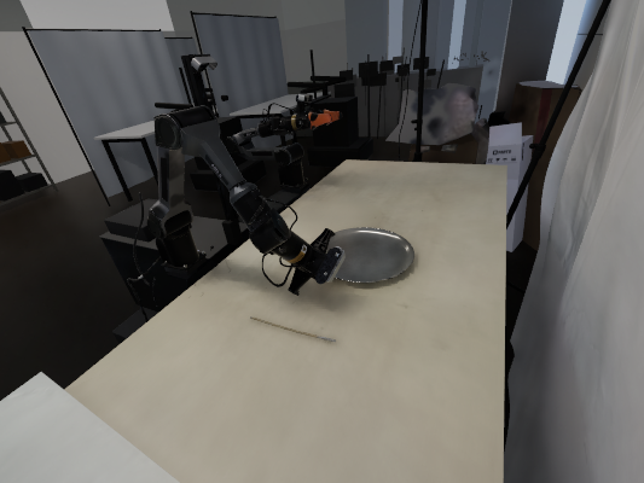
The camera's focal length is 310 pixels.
depth of point (482, 263)
Spell it out. -> Thirty inches.
depth of point (410, 208)
Spell it out. -> Forty-one inches.
depth of point (219, 146)
Spell it out. -> Twenty-two inches.
depth of point (427, 233)
Spell it out. -> Thirty-six inches.
depth of point (421, 108)
Spell it out. -> Sixty-four inches.
depth of point (499, 331)
Spell it out. -> Twenty-three inches.
Depth to point (429, 179), please. Spell it out. -> Forty-nine inches.
